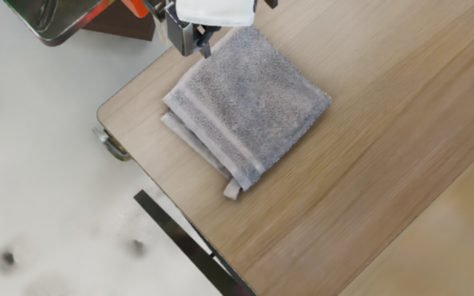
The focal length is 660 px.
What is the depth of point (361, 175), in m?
0.877
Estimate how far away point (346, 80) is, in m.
0.916
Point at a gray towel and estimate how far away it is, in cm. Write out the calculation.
Location: (243, 127)
Edge pixels: (196, 151), (288, 60)
Span in pixels = √((288 − 196)² + (151 − 60)²) = 129 px
Real span ≈ 17.6 cm
Depth = focal length × real span ÷ span in pixels = 660 × 17.6 ÷ 129 = 90.0 cm
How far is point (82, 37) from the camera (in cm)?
172.6
